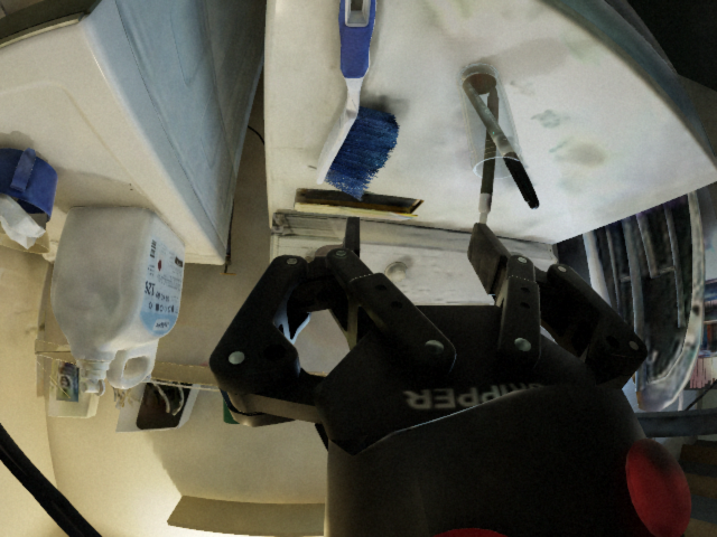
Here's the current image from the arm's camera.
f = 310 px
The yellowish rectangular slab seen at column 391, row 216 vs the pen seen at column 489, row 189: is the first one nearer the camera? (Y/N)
N

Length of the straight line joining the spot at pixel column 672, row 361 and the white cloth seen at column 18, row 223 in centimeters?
135.1 cm

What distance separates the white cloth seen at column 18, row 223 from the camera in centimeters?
17.2 cm

